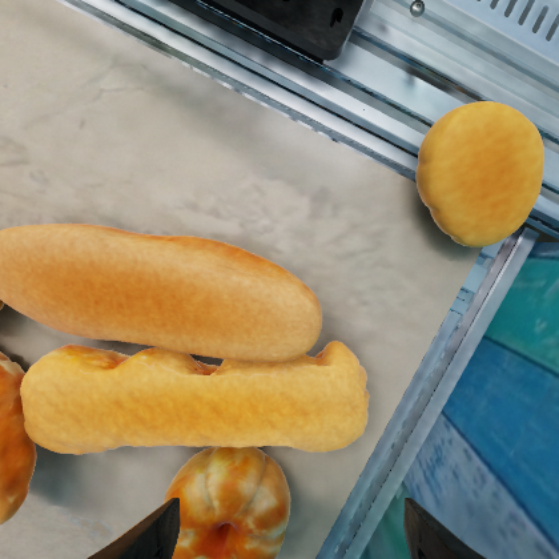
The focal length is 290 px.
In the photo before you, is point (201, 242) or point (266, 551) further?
point (266, 551)

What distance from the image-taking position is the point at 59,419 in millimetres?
188

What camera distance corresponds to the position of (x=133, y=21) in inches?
7.85

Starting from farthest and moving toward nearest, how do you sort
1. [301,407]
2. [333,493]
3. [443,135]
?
[333,493] > [301,407] > [443,135]

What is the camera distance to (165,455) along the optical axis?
0.233 meters

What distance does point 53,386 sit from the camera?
18.4 centimetres

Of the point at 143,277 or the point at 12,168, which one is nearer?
the point at 143,277

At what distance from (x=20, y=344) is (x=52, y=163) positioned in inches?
5.14

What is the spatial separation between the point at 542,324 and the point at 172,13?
0.340 meters

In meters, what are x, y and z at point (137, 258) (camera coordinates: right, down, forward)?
(-0.075, -0.011, 0.161)

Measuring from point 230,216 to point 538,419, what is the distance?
0.250 meters

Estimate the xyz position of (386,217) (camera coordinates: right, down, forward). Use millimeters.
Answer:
(77, -44, 195)

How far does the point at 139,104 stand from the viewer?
196 millimetres

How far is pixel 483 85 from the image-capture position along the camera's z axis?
179 mm

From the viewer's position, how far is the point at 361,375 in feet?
0.618

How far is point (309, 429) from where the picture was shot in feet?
0.607

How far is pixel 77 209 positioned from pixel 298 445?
0.713 feet
